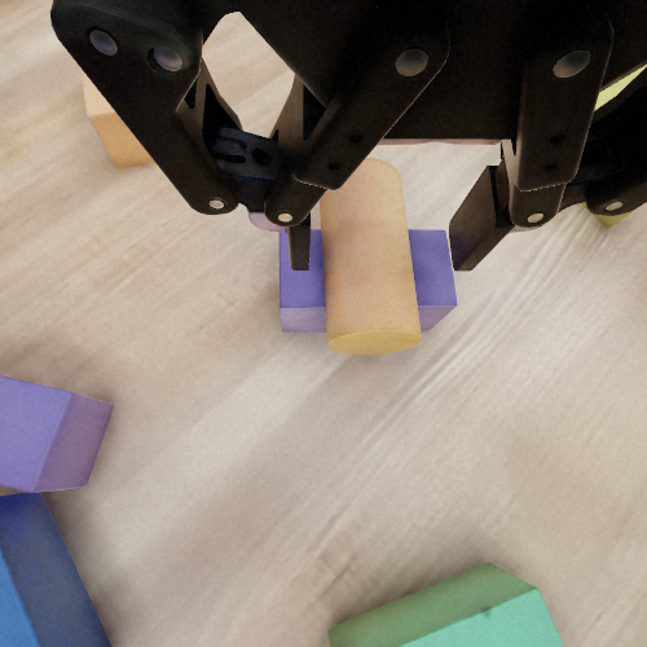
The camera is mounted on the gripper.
which one is more distant point column 399, row 306 or point column 321, row 403
point column 321, row 403

At what distance from the camera does the small green block located at column 431, row 626 appear? Answer in meters. Just the number.
0.146

Which of point column 295, row 426 and the light orange cylinder block located at column 365, row 320 is at the front, depth-wise?
light orange cylinder block located at column 365, row 320

